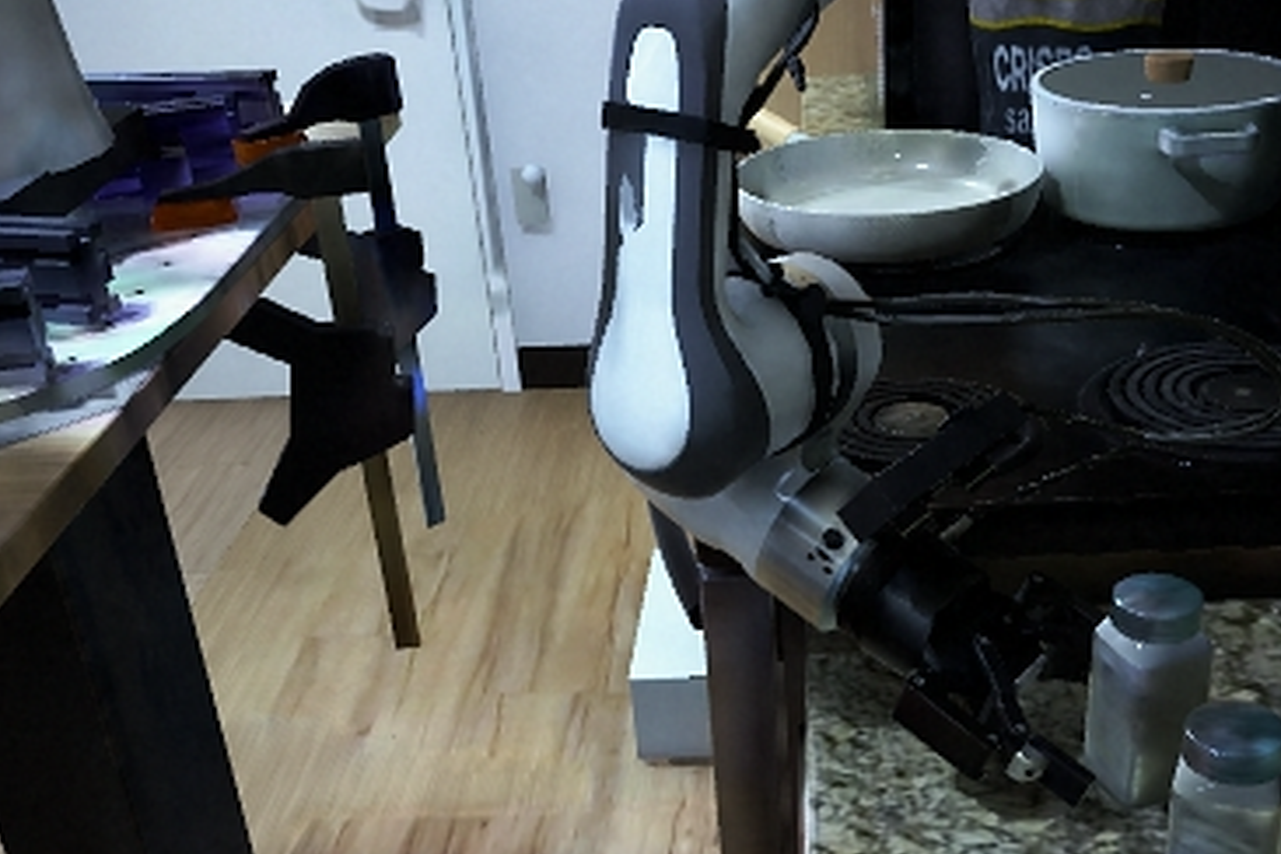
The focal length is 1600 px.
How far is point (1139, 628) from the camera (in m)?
0.788
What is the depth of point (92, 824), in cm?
71.8
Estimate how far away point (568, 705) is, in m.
2.474
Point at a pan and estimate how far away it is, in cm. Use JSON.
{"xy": [999, 190], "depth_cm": 154.0}
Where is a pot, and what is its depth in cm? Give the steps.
Location: (1153, 194)
Edges: (1167, 230), (1168, 116)
Size in pixels = √((1168 − 1167)² + (230 − 116)²) = 114 px
Physical size ≈ 10.1 cm
Distance = focal length × physical size ÷ size in pixels = 1600 × 10.1 ÷ 114 = 141.8 cm
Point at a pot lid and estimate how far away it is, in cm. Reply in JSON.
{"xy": [1111, 78], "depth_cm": 148.0}
